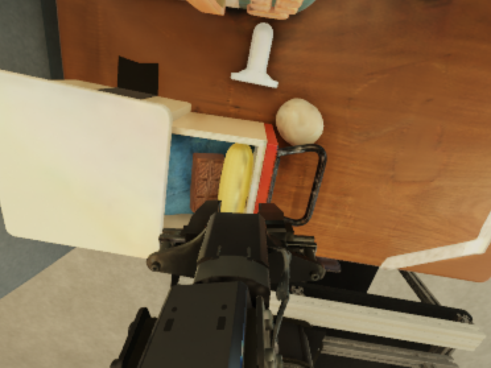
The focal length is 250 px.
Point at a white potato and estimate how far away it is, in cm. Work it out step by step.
Position in the image: (301, 120)
Edge pixels: (281, 105), (316, 140)
Span in pixels = √((316 − 281)² + (140 − 105)²) = 49 px
Actual span ≈ 5.2 cm
Distance from the camera = focal length × actual span / span in pixels = 250 × 5.2 / 49 = 26.5 cm
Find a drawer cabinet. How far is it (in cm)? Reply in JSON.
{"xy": [93, 170], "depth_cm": 20.4}
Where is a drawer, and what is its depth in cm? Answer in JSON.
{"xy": [261, 168], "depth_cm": 21.5}
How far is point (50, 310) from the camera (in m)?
1.393
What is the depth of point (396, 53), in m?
0.249
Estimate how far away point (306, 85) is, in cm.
26.4
